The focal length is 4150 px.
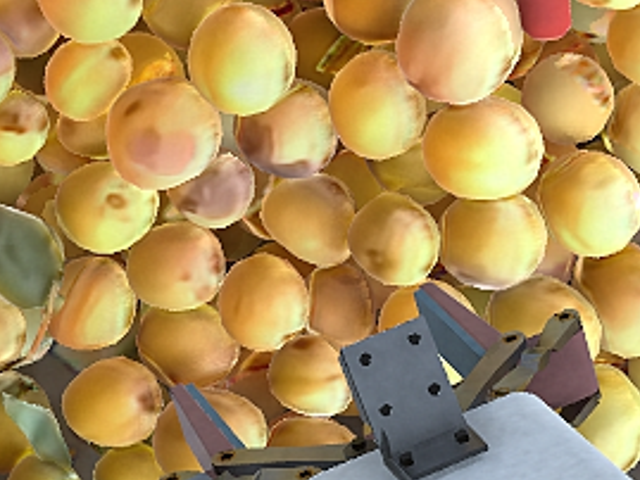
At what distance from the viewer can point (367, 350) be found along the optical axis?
4.004 feet

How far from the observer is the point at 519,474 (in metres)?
1.20

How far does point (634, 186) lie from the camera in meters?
1.44

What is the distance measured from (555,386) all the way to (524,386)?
3.3cm

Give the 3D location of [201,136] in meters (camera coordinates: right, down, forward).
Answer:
(-0.040, -0.035, 1.410)

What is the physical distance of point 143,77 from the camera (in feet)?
4.76

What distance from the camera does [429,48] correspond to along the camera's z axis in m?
1.40

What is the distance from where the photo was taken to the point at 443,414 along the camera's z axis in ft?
4.02

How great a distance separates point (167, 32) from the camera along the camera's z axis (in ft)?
4.67

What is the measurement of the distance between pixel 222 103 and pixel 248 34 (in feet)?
0.09

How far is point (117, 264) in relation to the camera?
1458mm

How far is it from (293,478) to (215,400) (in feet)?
0.65

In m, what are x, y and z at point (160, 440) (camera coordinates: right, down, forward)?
(-0.055, 0.070, 1.438)

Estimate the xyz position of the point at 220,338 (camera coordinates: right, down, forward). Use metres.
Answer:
(-0.035, 0.035, 1.456)

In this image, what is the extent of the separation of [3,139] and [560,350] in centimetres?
24.6

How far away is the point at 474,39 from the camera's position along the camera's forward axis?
139.6cm
